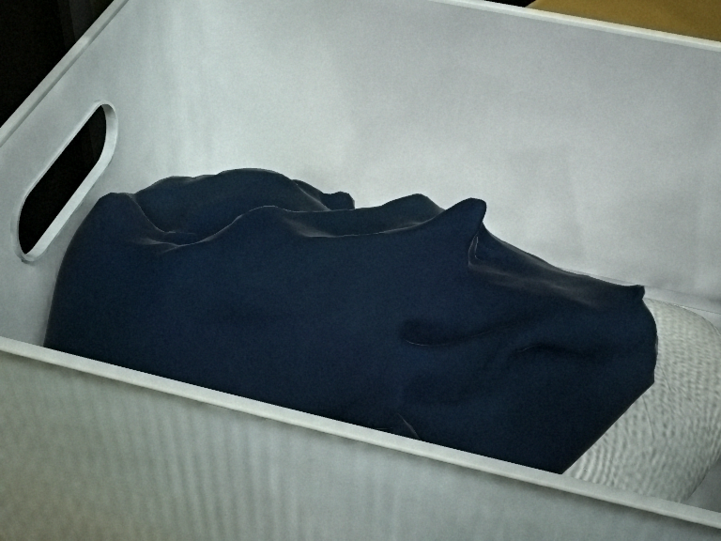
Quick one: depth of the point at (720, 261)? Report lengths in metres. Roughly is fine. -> approximately 0.62 meters
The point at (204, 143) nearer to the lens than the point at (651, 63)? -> no
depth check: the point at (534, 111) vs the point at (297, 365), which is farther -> the point at (534, 111)
